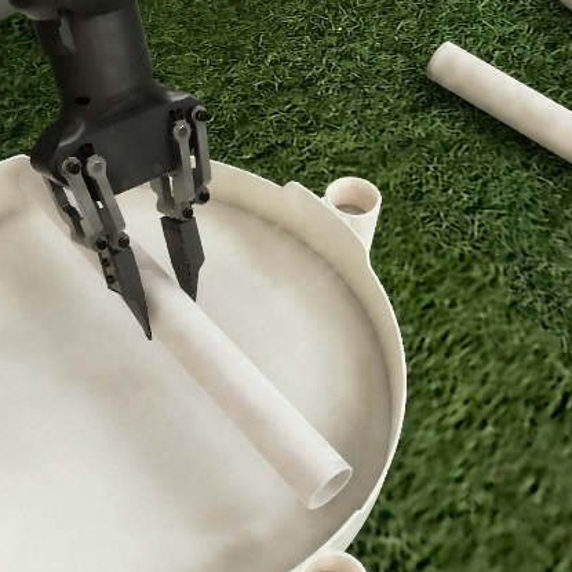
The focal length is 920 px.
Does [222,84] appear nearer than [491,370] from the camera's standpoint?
No

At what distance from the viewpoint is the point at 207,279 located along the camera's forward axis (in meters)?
0.584

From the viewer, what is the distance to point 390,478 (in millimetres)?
511

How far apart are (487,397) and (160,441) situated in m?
0.194

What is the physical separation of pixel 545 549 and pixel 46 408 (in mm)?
286

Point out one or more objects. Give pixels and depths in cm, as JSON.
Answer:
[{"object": "white tube", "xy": [188, 331], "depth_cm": 49.4}]

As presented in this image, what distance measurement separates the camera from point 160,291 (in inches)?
20.03

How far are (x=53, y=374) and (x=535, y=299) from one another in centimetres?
30.5

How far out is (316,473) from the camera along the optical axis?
0.446m

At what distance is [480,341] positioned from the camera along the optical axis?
57.2 cm

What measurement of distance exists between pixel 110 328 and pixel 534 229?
0.953ft

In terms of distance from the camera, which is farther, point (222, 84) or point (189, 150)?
point (222, 84)

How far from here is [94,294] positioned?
0.571 meters

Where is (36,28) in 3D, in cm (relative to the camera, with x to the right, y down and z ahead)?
(-11.8, -12.1, 43.3)

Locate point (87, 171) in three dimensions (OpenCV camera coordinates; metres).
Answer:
(-0.097, -0.056, 0.445)

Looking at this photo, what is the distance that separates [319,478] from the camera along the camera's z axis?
44.5cm

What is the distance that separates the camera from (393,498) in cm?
50.4
